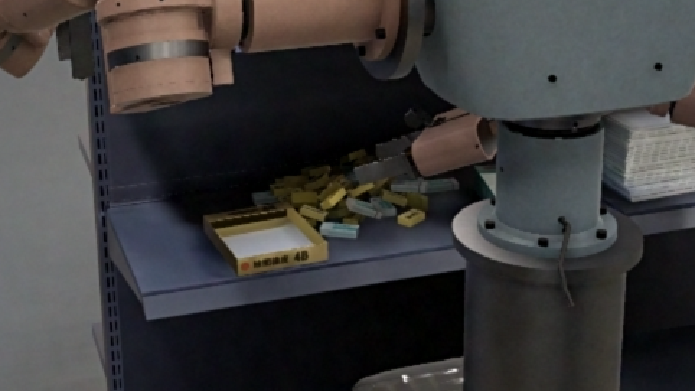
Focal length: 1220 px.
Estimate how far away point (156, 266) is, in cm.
162.3
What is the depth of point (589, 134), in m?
1.144
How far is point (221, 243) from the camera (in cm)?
164.1
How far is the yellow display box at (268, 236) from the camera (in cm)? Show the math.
Physical size ~ 13.8 cm
Endpoints: (216, 246), (315, 229)
Size in pixels = sqrt((315 - 216)**2 + (246 - 229)**2) = 100 px
Distance from the camera = focal length * physical size / size in pixels = 1220 * 13.8 / 100 = 168.4 cm
